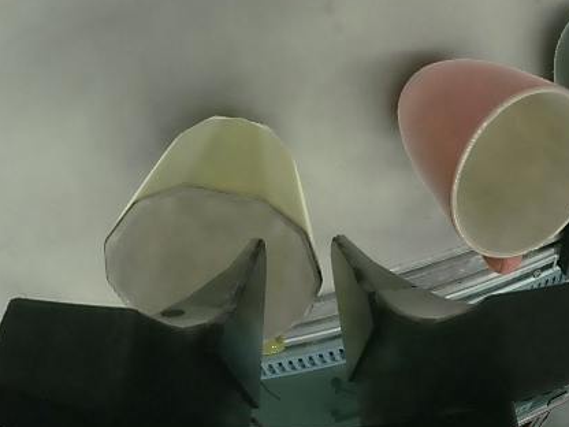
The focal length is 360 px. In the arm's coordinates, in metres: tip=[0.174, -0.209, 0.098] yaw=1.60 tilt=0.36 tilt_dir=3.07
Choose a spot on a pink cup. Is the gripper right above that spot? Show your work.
Pink cup: at (531, 159)
Going straight down, the gripper lands at: (291, 181)
Offset right in the picture ≈ 0.135 m
Offset up in the picture ≈ 0.011 m
Picture right, in the arm's axes = (cos(yaw), sin(yaw)) = (cos(1.60), sin(1.60)) = (-0.029, 1.000)
Picture up, in the arm's axes = (-sin(yaw), cos(yaw)) = (-1.000, -0.029)
Move = offset right * picture right + offset up * picture up = 0.135 * (-0.029, 1.000) + 0.011 * (-1.000, -0.029) = (-0.015, 0.135) m
Goal = tip + move = (0.174, -0.209) + (-0.015, 0.135) = (0.159, -0.074) m
Length of the move = sqrt((-0.015)^2 + 0.135^2) = 0.136 m
Lined up (within 0.02 m)? 0.136 >= 0.02, so no
